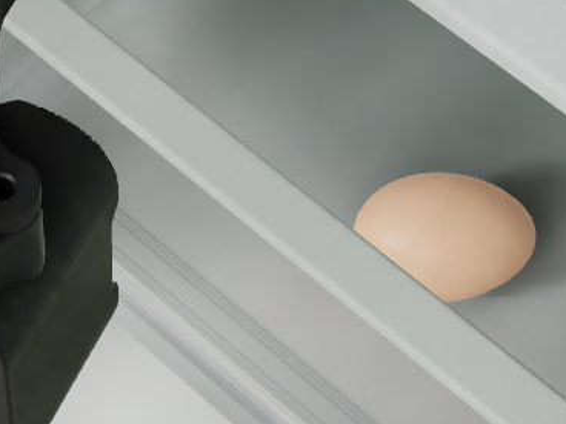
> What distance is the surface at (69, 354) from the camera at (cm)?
approximately 24.3 cm
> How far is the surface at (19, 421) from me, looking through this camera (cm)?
approximately 23.2 cm
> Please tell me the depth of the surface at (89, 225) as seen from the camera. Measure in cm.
approximately 22.9 cm
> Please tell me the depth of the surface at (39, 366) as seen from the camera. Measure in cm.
approximately 23.1 cm
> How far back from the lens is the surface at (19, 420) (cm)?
approximately 23.1 cm
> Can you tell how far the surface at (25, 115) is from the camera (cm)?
approximately 22.7 cm
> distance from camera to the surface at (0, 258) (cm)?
approximately 21.1 cm
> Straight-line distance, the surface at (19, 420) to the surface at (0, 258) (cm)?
approximately 2.9 cm
